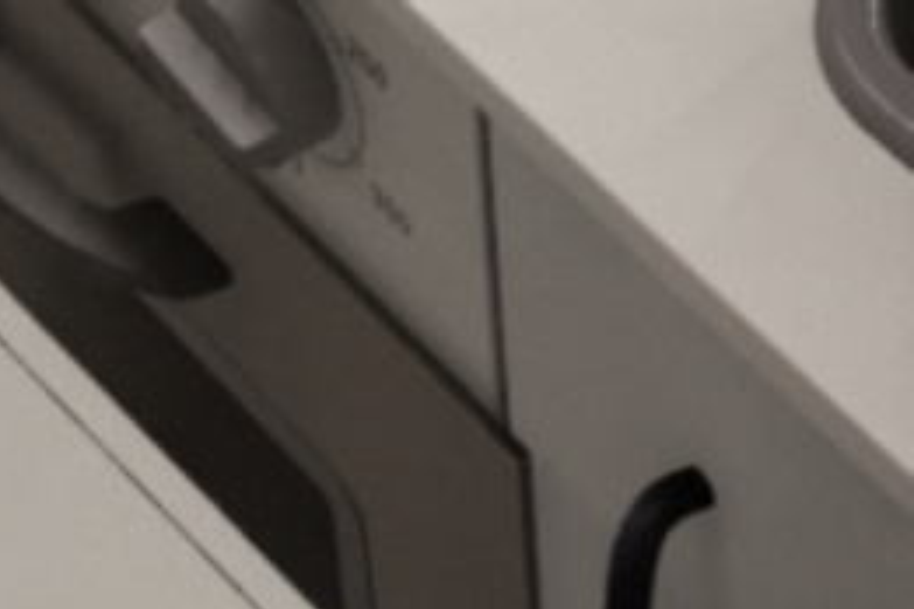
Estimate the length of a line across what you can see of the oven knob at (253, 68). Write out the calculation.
Physical size ≈ 3.1 cm
Endpoints: (189, 117), (313, 24)
Apparent size = sqrt((313 - 189)^2 + (117 - 24)^2) = 155 px
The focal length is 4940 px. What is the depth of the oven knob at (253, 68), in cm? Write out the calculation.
Distance from the camera = focal length * physical size / apparent size = 4940 * 3.1 / 155 = 98.8 cm
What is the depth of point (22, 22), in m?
1.089
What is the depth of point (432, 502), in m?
1.015
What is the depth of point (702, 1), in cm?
88.1
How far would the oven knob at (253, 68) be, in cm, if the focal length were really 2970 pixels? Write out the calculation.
Distance from the camera = focal length * physical size / apparent size = 2970 * 3.1 / 155 = 59.4 cm
